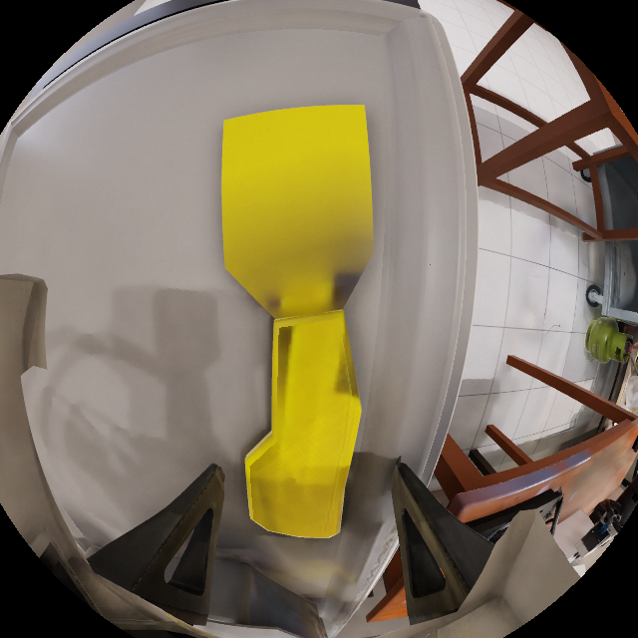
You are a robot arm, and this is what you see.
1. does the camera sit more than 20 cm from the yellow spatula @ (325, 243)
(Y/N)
N
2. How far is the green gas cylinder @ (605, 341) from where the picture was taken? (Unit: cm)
73.0
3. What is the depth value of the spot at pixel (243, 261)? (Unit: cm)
8.5
